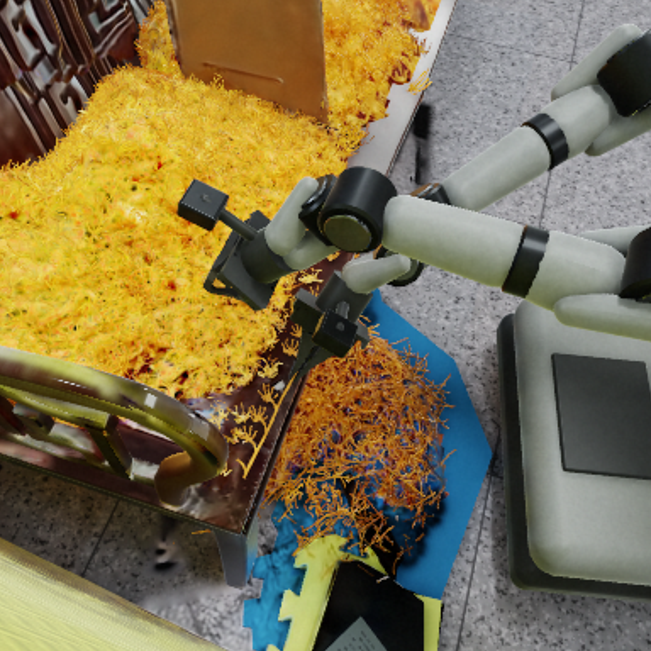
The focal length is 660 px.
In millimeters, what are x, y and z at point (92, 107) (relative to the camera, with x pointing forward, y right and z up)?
(1064, -370, 345)

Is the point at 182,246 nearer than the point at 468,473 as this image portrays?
Yes

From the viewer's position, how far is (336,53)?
116.6 cm

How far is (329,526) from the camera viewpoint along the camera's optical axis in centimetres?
105.2

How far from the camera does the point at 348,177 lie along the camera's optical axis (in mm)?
624

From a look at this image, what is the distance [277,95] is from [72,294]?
505 millimetres

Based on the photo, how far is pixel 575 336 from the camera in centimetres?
109.4

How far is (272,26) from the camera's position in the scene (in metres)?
0.984

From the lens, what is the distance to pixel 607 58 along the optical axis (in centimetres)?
76.4

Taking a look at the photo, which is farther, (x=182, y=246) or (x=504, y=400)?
(x=504, y=400)

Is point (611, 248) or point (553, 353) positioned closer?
point (611, 248)

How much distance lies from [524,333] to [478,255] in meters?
0.564

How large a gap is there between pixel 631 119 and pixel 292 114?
541mm

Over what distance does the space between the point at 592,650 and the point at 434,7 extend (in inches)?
45.73

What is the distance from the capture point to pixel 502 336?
1.209 metres

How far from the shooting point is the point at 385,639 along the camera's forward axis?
95.5 centimetres

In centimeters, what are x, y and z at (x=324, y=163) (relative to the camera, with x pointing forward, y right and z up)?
(102.6, -0.2, 24.6)
